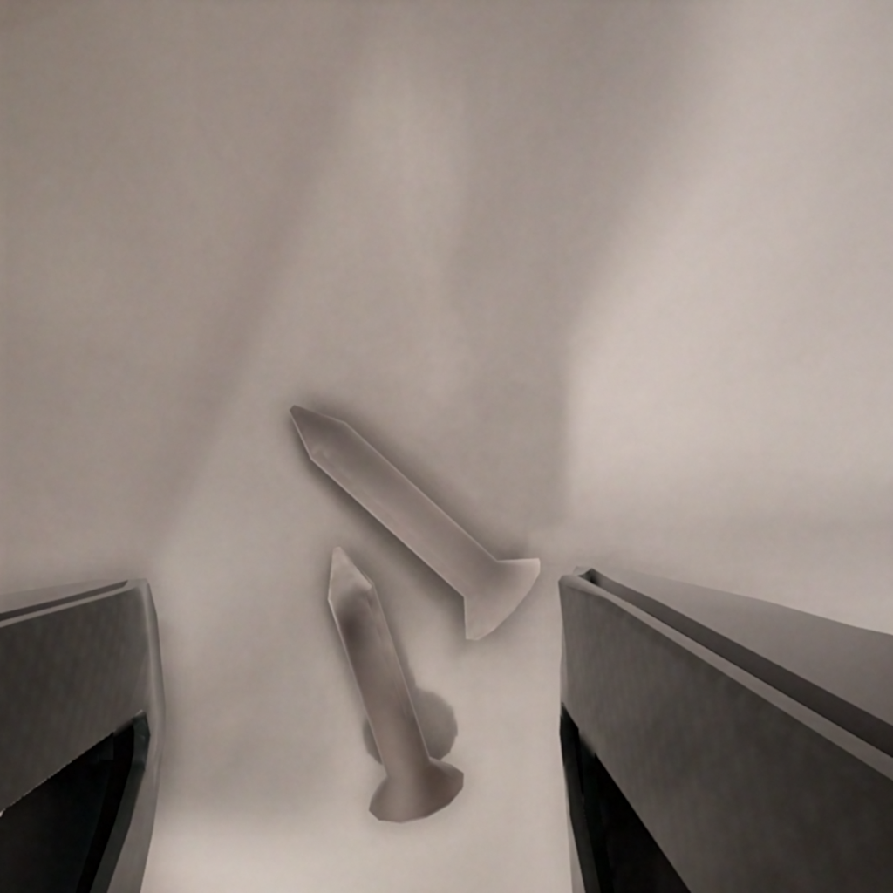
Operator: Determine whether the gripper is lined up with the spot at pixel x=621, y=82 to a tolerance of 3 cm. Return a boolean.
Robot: false
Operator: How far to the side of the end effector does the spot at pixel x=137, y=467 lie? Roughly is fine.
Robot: That's 2 cm to the left.
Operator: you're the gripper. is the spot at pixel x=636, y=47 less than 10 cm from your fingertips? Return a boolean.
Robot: true
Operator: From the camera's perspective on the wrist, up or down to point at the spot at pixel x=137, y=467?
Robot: Up in the wrist-cam view.
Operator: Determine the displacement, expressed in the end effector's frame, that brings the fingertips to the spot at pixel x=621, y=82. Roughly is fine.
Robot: Shift 2 cm to the right, 4 cm up and 2 cm forward.
